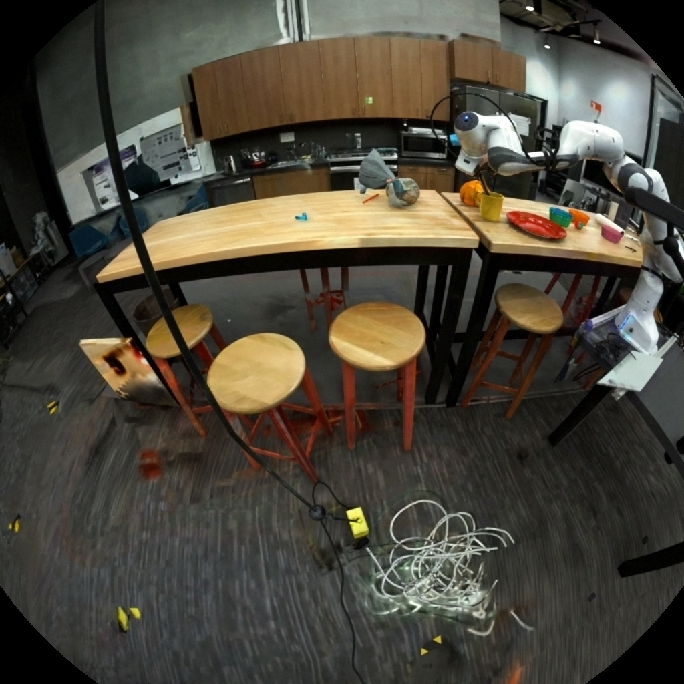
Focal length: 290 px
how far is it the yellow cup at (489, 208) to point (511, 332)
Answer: 89.2 cm
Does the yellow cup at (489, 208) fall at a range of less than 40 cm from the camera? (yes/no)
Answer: No
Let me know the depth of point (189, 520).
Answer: Roughly 105.8 cm from the viewpoint.
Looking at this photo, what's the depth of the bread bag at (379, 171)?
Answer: 101.7 cm, roughly.
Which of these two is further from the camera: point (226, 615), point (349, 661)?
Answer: It's point (226, 615).
